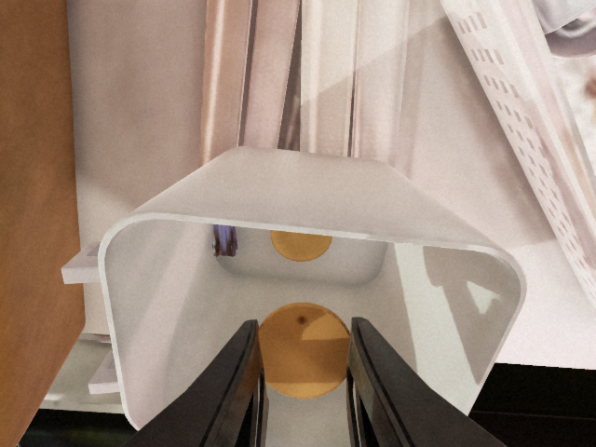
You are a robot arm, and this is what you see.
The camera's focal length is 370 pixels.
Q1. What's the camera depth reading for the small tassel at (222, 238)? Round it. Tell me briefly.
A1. Somewhere near 15 centimeters.

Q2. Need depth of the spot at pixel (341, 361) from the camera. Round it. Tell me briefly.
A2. Estimated at 10 centimeters.

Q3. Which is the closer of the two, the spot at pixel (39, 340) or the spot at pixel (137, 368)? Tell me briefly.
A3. Going with the spot at pixel (137, 368).

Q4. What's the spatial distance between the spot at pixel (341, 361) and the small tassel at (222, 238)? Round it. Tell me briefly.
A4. roughly 8 centimeters

